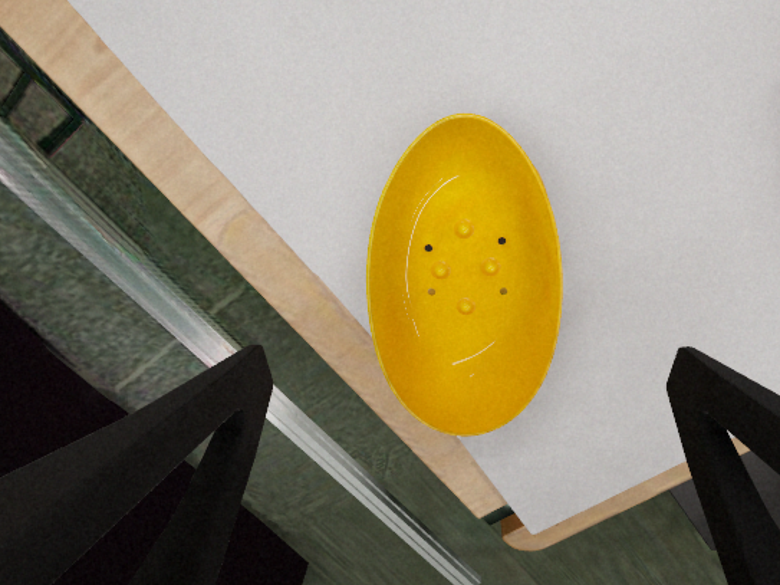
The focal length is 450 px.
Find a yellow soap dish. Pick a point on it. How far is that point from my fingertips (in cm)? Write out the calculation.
Where the fingertips would meet: pixel (469, 366), depth ≈ 11.0 cm
Yellow soap dish: pixel (479, 319), depth ≈ 20.7 cm
Forward = object depth − fingertip depth = 20.7 − 11.0 = 9.7 cm
Right of the fingertips ≈ 0.8 cm
Down from the fingertips ≈ 0.3 cm
Distance = √(forward² + right² + down²) = √(9.7² + 0.8² + 0.3²) = 9.7 cm
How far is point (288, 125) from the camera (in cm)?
19.9
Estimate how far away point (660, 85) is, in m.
0.191
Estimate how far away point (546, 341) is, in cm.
17.9
